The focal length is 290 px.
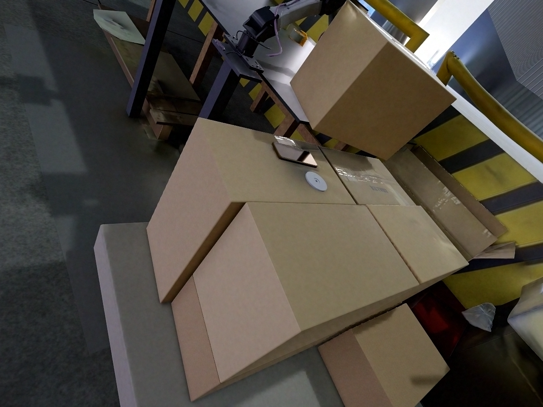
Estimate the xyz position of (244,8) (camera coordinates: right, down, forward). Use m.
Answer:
(-0.154, -1.134, 1.682)

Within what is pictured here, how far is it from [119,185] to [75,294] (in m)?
0.54

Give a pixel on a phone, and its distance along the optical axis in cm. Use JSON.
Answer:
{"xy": [288, 151], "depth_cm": 91.3}

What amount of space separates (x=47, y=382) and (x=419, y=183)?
173.9 cm

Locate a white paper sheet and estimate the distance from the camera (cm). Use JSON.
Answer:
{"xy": [119, 20], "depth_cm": 208.2}

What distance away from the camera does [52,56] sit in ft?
5.43

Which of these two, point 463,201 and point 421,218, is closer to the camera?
point 421,218

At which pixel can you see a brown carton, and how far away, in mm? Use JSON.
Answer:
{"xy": [348, 265], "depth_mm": 693}

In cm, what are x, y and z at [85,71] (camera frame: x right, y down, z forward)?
(-111.0, -78.7, 172.5)

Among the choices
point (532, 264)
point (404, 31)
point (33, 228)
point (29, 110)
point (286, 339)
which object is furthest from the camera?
point (404, 31)

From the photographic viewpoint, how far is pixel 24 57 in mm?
1535

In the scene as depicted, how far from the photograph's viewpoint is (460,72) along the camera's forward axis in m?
1.63

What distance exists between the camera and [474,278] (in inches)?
65.48

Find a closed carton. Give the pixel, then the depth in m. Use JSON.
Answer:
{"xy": [388, 101], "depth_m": 0.984}

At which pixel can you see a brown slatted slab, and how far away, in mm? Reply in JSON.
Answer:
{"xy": [189, 122], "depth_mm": 1733}

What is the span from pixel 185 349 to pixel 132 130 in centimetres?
124.5

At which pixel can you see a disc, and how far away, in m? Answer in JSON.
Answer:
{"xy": [322, 185], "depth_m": 0.895}

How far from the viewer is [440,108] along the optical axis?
1.07 metres

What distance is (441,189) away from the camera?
1.55 metres

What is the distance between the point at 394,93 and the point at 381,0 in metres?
1.47

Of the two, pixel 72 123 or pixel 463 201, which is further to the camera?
pixel 463 201

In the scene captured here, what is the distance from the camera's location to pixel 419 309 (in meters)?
1.42

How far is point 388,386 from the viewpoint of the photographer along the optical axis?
95.4 centimetres
